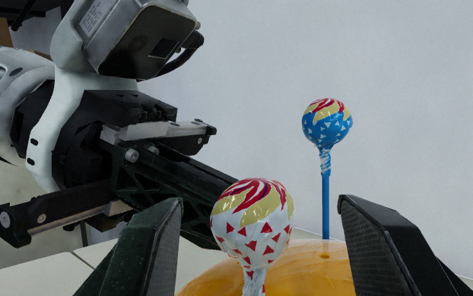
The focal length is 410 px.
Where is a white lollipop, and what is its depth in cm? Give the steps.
Pixel: (240, 228)
Edge pixels: (210, 215), (284, 251)
Span in the image = √((284 - 210)² + (251 - 215)²) = 82 px
Real span ≈ 2.3 cm
Depth = focal length × real span / span in the image = 410 × 2.3 / 82 = 11.5 cm
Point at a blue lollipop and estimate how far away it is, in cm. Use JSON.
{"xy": [334, 120], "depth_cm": 19.8}
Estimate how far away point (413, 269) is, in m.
0.072
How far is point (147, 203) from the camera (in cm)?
18.2
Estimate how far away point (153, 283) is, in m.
0.074
